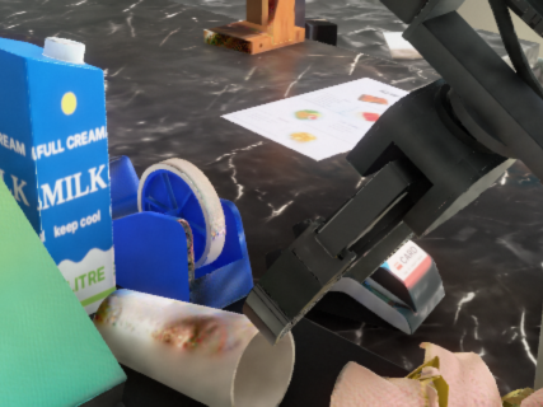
Measured from the camera, the white menu sheet at (294, 126) is 1403 millimeters away.
Out of the surface at (288, 295) and the brown wooden stand at (262, 26), the one further from the camera is the brown wooden stand at (262, 26).
The camera is separated from the surface at (176, 229) by 727 millimeters.
Relative to the camera, the surface at (23, 172) sits at a depth of 685 millimeters.
